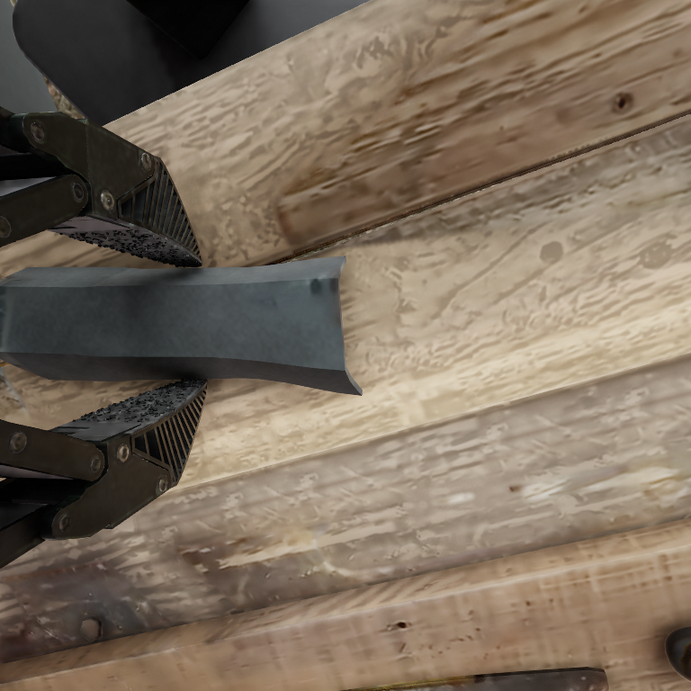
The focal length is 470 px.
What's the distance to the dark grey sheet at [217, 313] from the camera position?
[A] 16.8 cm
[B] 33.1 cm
A
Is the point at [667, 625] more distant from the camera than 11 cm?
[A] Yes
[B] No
A
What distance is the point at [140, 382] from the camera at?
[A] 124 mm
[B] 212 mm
B
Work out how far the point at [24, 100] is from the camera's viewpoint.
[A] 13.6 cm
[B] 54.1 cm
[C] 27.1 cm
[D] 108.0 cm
D
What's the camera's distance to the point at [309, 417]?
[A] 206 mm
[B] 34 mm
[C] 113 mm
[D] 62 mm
A
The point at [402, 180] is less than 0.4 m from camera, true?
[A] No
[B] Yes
B
